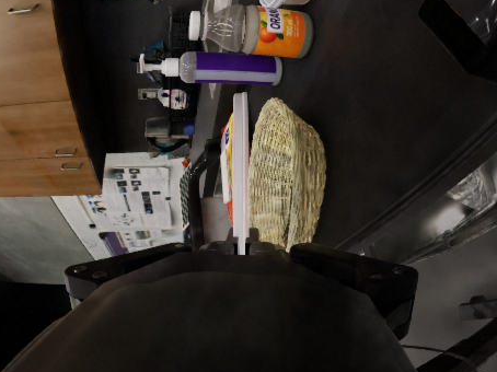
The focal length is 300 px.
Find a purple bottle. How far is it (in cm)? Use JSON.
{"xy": [201, 62], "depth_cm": 39.5}
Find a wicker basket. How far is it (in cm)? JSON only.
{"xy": [310, 144], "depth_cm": 30.1}
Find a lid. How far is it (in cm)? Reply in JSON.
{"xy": [243, 164], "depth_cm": 14.7}
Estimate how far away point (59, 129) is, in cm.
106.3
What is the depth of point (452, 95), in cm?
15.9
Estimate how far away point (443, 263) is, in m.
0.962
